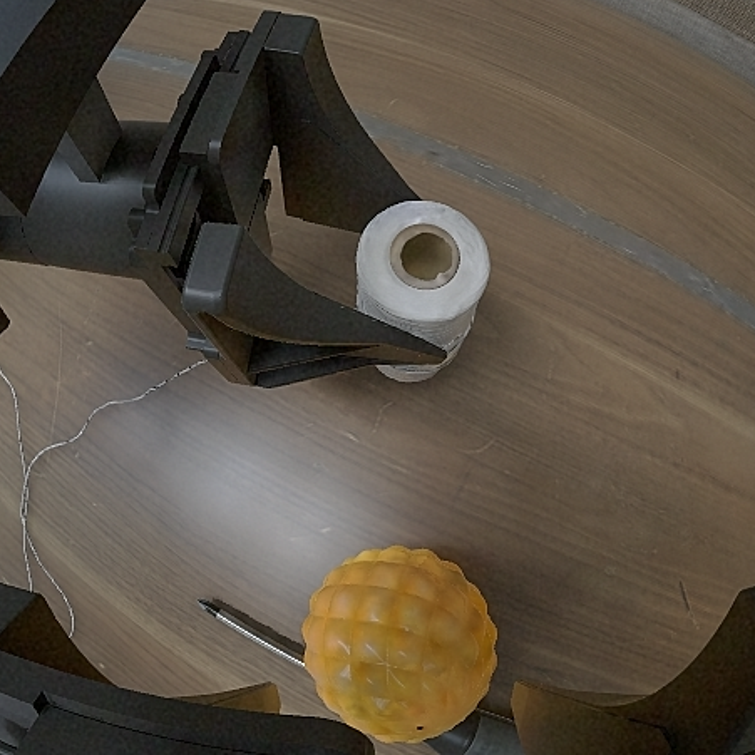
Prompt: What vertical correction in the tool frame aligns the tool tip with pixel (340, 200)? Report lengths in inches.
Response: Up by 6.0 inches.

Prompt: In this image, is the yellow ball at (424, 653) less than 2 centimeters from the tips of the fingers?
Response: No.

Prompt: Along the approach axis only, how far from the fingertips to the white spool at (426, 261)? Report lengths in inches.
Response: About 4.0 inches.

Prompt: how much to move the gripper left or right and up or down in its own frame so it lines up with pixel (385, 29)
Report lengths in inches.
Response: Left by 0.3 inches, up by 12.8 inches.

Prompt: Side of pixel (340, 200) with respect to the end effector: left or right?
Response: Left.

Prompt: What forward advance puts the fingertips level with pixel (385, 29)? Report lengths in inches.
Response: About 11.8 inches.

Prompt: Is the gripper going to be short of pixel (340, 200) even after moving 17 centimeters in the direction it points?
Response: No.

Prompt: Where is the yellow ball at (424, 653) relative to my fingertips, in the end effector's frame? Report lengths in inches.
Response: Right by 0.4 inches, down by 0.6 inches, forward by 1.4 inches.

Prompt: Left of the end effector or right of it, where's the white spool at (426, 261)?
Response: Right.

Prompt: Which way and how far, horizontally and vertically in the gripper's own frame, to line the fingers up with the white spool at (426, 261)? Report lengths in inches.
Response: Right by 0.5 inches, up by 5.0 inches.

